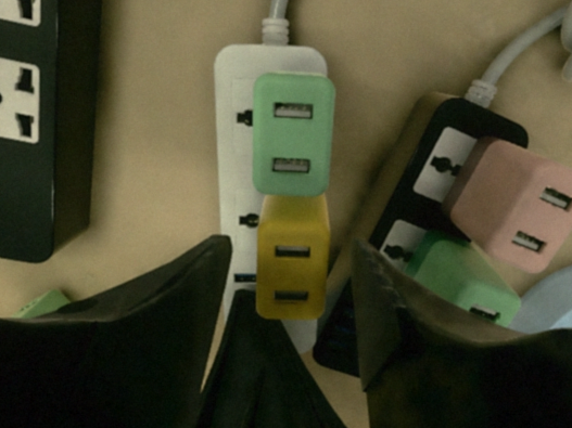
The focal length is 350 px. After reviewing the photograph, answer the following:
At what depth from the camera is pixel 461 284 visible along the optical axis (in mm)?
132

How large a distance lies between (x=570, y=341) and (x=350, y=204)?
17.1cm

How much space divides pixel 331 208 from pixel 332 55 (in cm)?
8.4

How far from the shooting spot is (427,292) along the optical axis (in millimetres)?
89

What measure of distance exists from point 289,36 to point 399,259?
0.412ft

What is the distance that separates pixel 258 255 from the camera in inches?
5.09

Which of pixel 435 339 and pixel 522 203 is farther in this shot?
pixel 522 203

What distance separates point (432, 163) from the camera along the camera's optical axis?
17.1 cm

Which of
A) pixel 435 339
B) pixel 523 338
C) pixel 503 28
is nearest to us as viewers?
pixel 523 338

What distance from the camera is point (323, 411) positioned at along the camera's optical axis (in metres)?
0.166

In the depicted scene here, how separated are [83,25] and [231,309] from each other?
0.482 ft

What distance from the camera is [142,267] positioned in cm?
22.3

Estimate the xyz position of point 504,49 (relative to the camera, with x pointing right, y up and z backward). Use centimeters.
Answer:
(11.0, 8.3, -15.8)

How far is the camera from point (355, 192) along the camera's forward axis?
0.198 meters

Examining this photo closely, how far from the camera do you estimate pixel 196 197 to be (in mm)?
204

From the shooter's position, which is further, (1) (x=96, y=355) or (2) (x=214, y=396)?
(2) (x=214, y=396)

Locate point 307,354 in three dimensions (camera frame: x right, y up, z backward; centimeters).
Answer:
(1.7, -8.9, -24.4)

